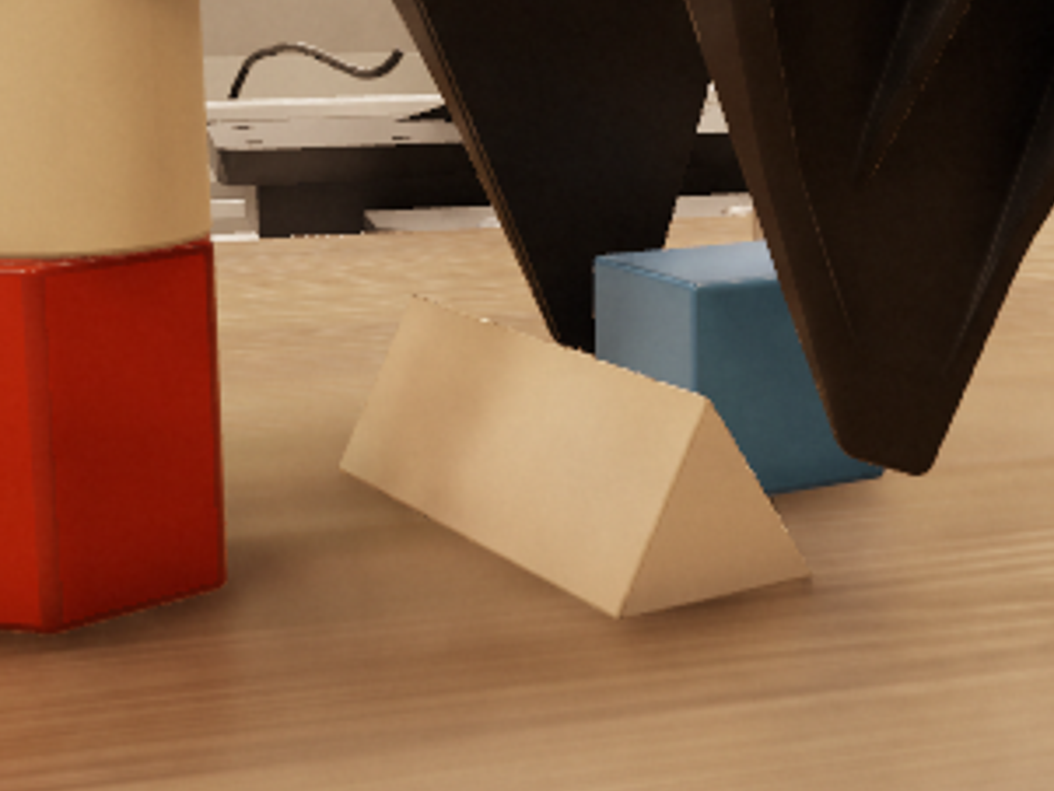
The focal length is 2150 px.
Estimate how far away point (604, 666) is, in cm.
22.1
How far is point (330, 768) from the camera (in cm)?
19.6
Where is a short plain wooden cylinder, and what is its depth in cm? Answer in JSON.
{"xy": [113, 148], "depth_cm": 22.6}
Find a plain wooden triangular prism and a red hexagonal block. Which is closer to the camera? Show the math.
Plain wooden triangular prism: at (527, 491), depth ≈ 25.7 cm
Red hexagonal block: at (47, 498), depth ≈ 22.7 cm
Depths: 22.7 < 25.7
Closer: red hexagonal block
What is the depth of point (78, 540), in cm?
23.0
